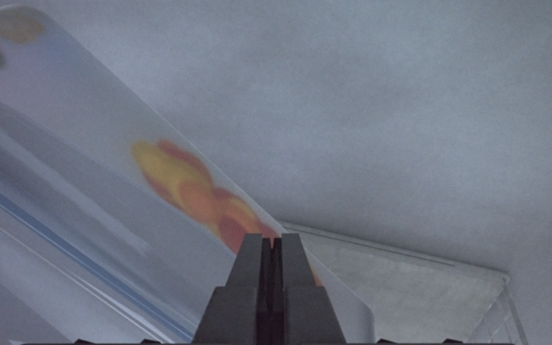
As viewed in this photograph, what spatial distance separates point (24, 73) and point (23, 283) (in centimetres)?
5.3

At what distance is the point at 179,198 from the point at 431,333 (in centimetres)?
37.8

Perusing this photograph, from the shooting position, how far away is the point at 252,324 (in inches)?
2.78

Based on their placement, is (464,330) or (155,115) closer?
(155,115)

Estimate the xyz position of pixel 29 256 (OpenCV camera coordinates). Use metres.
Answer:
(-0.054, 0.019, 0.103)

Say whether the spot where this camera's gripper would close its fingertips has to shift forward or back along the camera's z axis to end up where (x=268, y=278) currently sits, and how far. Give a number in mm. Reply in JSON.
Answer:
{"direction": "back", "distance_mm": 23}

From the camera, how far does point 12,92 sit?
114 mm

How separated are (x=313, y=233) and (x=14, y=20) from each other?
0.310 m

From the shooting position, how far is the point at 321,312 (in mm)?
73

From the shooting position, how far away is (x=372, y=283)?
16.34 inches

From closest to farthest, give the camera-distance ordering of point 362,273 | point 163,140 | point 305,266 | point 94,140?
1. point 305,266
2. point 94,140
3. point 163,140
4. point 362,273

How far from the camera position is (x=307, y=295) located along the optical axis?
0.079 meters

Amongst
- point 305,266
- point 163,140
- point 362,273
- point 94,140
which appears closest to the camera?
point 305,266

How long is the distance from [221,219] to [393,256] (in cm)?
28.3

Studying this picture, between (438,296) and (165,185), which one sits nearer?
(165,185)

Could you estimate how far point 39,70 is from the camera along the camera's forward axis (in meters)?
0.125

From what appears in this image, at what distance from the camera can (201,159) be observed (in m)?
0.159

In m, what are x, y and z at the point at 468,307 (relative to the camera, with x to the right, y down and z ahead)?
(0.171, 0.120, 0.416)

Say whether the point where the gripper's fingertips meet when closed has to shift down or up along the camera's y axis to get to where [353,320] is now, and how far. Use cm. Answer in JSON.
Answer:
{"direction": "down", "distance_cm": 3.2}

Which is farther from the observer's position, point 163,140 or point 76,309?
point 163,140

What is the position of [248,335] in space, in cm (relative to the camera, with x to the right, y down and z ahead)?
(-0.4, 2.3, 6.7)

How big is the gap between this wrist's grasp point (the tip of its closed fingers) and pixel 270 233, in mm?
44

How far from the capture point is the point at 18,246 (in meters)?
0.102

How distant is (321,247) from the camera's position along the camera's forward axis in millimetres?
399

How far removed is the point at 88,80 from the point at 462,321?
40.2 cm

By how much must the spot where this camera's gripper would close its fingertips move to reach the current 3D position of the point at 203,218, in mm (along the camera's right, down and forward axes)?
(-21, -10, 20)

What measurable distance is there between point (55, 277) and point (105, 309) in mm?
13
